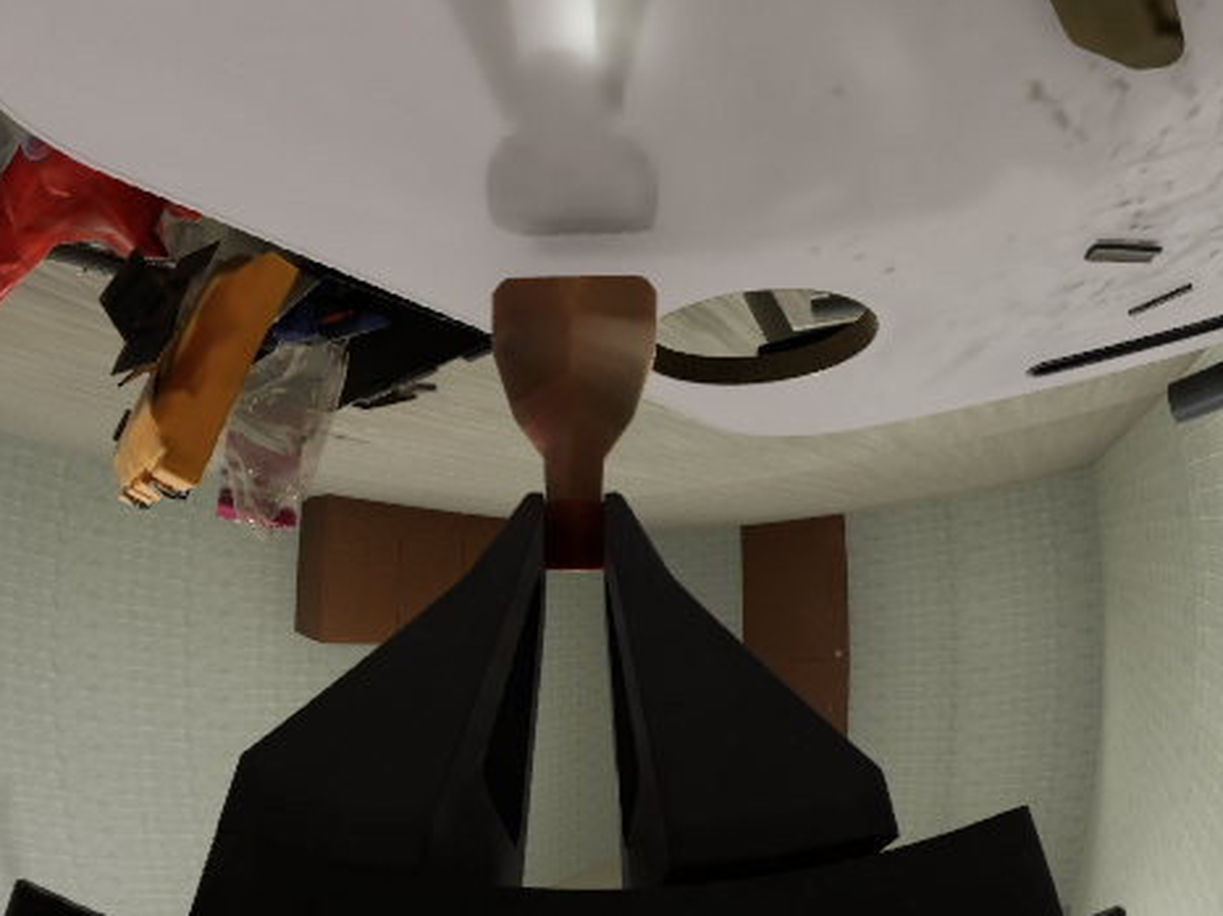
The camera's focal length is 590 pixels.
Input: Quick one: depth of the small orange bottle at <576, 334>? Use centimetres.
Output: 11.3 centimetres.
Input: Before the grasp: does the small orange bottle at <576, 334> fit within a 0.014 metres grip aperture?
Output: No.
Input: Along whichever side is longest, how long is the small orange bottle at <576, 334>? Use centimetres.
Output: 4.4 centimetres.
